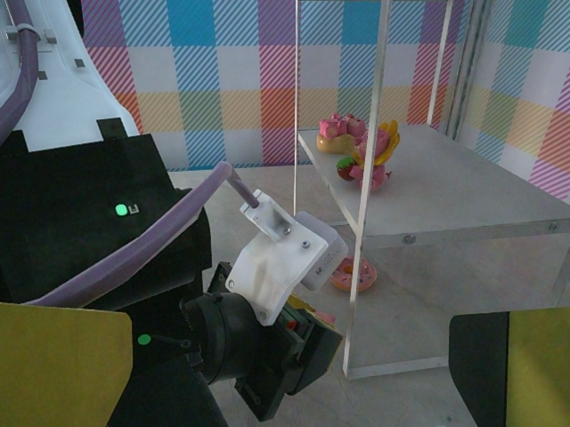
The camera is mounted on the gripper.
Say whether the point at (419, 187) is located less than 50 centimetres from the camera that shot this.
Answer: yes
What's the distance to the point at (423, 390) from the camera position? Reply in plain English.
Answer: In camera coordinates, the point at (423, 390) has a depth of 34.8 centimetres.
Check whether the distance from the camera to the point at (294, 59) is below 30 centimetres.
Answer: no
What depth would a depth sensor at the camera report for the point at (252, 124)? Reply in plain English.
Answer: Measured from the camera, the point at (252, 124) is 84.6 centimetres away.
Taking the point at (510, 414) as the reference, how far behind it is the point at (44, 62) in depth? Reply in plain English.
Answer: From the camera, the point at (44, 62) is more distant than the point at (510, 414) by 10.2 centimetres.
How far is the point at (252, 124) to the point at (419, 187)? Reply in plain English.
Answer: The segment joining the point at (252, 124) and the point at (419, 187) has a length of 55.5 centimetres.
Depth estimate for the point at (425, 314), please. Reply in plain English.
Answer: The point at (425, 314) lies at roughly 43.4 centimetres from the camera.
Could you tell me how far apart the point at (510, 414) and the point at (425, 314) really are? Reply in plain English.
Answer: As the crow flies, the point at (510, 414) to the point at (425, 314) is 40.0 centimetres.
